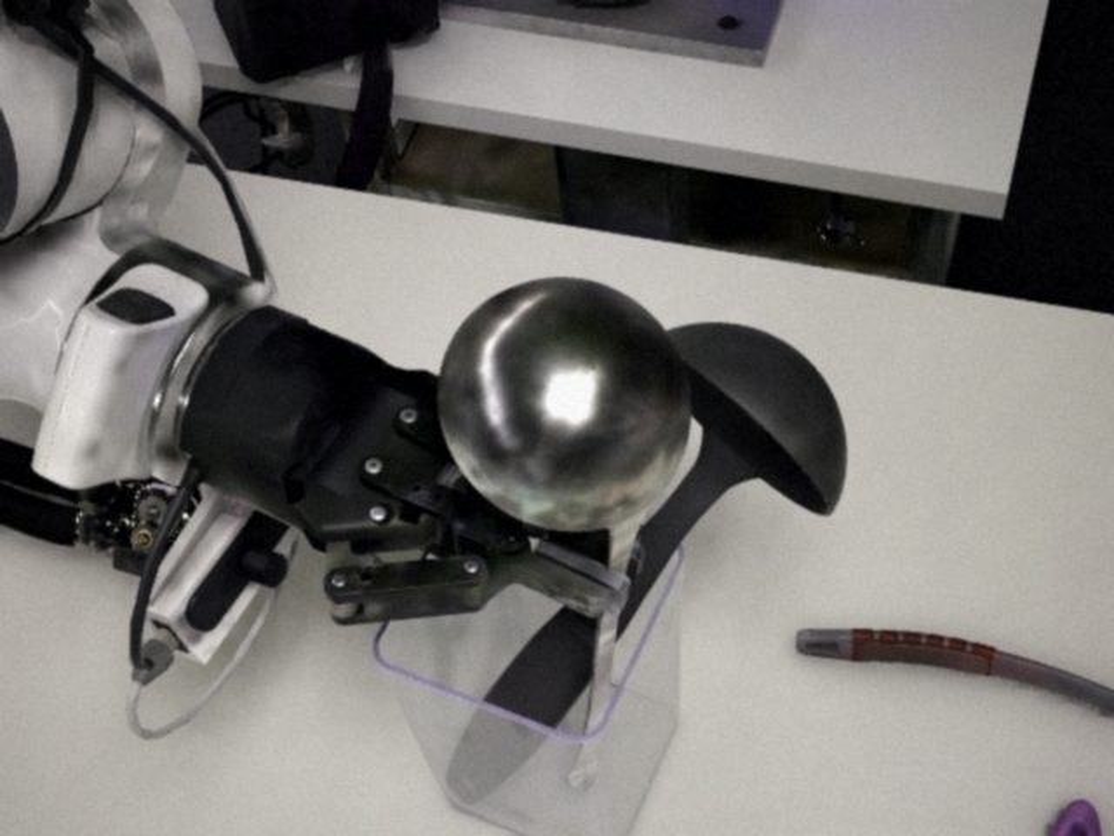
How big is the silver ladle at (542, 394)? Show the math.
Real size ≈ 8.8 cm
Edge pixels: (447, 347), (680, 463)
Size in the image = sqrt((680 - 447)^2 + (463 - 347)^2) = 260 px
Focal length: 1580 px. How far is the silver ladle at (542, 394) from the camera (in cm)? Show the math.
Distance from the camera = focal length * real size / size in the image = 1580 * 8.8 / 260 = 53.5 cm
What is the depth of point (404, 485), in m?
0.59
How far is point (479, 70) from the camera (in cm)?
107.6
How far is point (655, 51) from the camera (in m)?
1.07
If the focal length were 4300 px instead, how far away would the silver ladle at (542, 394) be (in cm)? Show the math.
Distance from the camera = focal length * real size / size in the image = 4300 * 8.8 / 260 = 145.5 cm
